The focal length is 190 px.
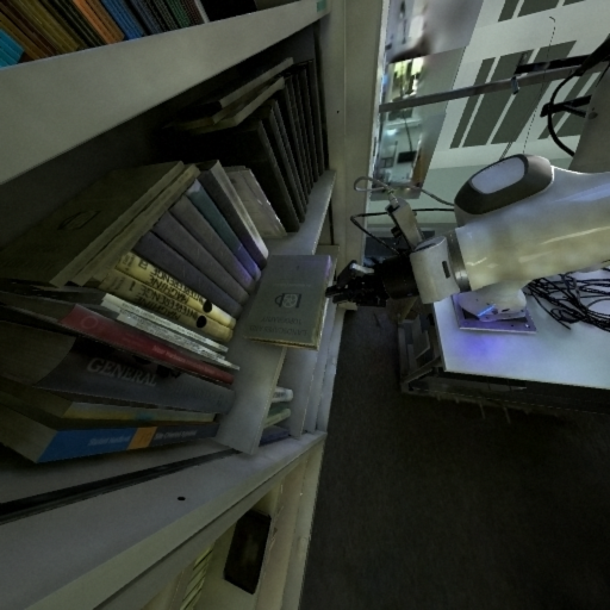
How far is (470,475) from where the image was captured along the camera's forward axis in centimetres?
106.7

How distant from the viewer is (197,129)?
0.368 meters

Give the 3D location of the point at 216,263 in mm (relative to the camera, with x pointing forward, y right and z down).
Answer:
(371, -176, -82)

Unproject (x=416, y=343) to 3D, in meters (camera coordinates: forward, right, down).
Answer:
(1.313, 0.784, 0.272)

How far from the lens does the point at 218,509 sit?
0.611ft

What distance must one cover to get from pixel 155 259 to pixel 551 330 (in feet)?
4.080

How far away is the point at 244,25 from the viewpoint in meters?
0.196

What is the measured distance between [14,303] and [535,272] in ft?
1.724

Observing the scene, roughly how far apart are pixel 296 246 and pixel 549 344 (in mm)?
995

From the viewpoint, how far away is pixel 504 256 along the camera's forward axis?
0.202 meters

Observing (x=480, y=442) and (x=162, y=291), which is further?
(x=480, y=442)

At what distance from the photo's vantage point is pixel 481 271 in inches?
8.60

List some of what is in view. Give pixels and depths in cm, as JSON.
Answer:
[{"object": "journal issues", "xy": [47, 30], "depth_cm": 15.8}, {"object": "cream volume", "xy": [126, 267], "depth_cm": 23.4}, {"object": "red book", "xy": [92, 329], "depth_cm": 16.7}, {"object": "white journal", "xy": [174, 328], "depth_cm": 29.1}]

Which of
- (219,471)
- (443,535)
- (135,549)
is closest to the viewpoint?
(135,549)

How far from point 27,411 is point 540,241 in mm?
510

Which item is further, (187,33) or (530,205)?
(530,205)

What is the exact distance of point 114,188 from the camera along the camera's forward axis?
0.915 ft

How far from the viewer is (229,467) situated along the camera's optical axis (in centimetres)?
25.7
